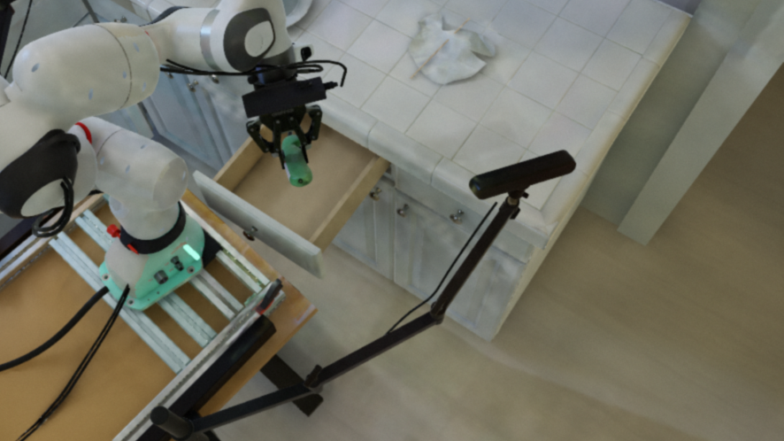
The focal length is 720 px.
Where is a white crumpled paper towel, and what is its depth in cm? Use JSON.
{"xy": [456, 53], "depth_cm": 150.6}
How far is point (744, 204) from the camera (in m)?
2.341
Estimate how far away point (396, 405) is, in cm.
214.7
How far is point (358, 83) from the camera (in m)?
1.528
